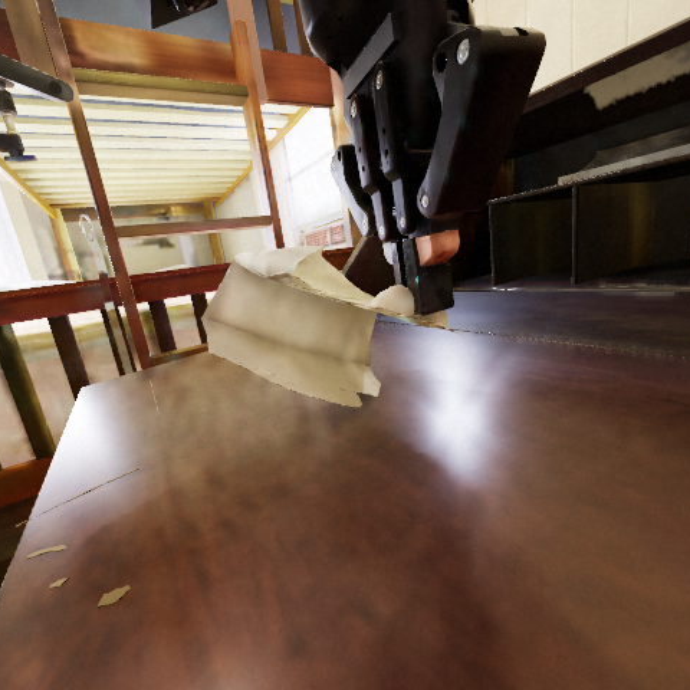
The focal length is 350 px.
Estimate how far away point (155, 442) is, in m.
0.224
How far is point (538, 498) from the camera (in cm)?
12.4
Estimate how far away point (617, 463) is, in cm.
13.3
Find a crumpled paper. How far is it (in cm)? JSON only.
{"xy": [309, 306], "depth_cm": 23.7}
